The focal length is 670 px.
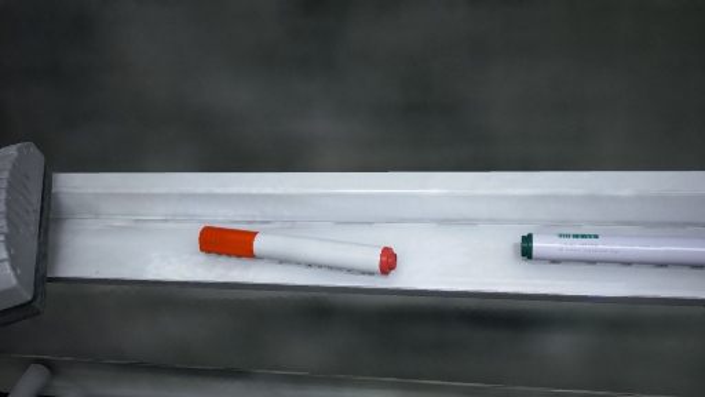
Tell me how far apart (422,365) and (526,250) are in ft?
2.104

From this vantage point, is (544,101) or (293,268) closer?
(293,268)

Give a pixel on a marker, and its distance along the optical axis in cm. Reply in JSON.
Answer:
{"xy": [558, 241], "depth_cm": 40.2}

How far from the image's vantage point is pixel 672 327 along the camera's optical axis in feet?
2.871

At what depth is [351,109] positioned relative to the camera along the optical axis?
76.0cm

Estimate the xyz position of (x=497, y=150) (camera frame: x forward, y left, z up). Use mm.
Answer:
(760, -165, 54)

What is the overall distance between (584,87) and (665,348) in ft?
1.367

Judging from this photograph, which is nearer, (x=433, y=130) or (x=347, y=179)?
(x=347, y=179)

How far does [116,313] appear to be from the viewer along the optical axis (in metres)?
1.062

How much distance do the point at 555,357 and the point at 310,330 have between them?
0.356 m

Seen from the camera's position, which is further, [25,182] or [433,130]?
[433,130]

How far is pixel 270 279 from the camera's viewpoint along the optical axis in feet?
1.414

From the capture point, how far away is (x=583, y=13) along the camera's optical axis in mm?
649

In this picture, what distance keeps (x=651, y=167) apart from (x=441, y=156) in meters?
0.231

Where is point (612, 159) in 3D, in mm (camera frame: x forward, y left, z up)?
(741, -287, 43)

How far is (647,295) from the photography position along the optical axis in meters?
0.366

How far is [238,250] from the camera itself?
44.4cm

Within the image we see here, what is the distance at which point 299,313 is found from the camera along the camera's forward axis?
0.986 metres
